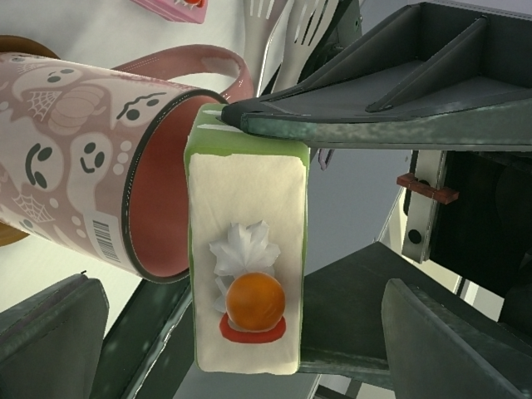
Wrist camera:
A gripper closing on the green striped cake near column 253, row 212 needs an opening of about 3 cm.
